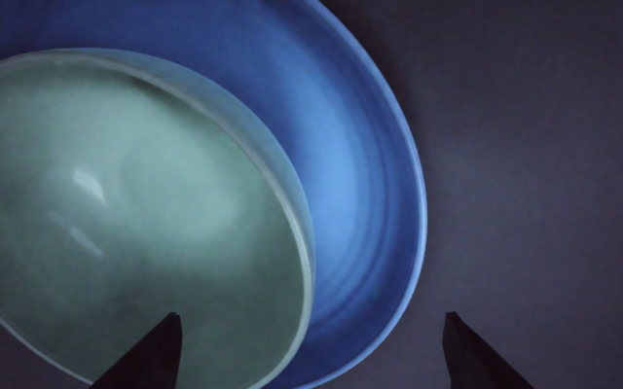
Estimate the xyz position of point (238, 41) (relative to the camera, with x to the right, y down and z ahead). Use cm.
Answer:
(-2.6, -5.4, 19.1)

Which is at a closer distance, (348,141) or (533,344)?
(348,141)

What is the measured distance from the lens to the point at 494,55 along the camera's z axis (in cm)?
17.8

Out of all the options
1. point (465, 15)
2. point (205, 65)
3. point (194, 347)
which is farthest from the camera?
point (194, 347)

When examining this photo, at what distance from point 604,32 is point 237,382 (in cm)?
16.9

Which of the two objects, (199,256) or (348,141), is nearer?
(348,141)

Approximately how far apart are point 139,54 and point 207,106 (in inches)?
1.21

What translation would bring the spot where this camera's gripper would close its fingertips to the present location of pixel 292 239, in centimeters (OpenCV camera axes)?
(-0.8, -2.1, 5.2)

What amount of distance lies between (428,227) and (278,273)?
2.43 inches

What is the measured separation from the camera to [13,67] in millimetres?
151

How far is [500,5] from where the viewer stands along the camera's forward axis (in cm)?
17.1

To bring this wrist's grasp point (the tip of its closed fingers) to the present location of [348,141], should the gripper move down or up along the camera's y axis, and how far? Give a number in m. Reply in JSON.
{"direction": "up", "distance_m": 0.057}

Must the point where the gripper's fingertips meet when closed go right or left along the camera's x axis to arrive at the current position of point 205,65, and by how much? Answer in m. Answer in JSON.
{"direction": "left", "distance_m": 0.040}

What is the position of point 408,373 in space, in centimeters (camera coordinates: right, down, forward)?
(4.5, 8.3, 25.1)

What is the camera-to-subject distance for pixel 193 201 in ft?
0.73

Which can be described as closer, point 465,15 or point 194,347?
point 465,15

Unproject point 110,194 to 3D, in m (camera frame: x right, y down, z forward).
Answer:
(-0.085, 0.000, 0.228)

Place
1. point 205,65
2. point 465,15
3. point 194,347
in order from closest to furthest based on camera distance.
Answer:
point 465,15 < point 205,65 < point 194,347

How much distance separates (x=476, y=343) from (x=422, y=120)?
8.9 cm

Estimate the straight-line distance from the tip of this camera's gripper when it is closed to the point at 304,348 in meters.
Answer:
0.10

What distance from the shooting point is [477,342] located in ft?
0.43

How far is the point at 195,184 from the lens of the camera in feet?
0.71

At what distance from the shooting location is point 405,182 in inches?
7.39

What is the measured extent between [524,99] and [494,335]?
10.4 cm

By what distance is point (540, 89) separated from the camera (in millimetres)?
180

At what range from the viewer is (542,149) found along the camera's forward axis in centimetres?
18.8

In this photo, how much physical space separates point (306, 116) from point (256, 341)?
0.285 ft
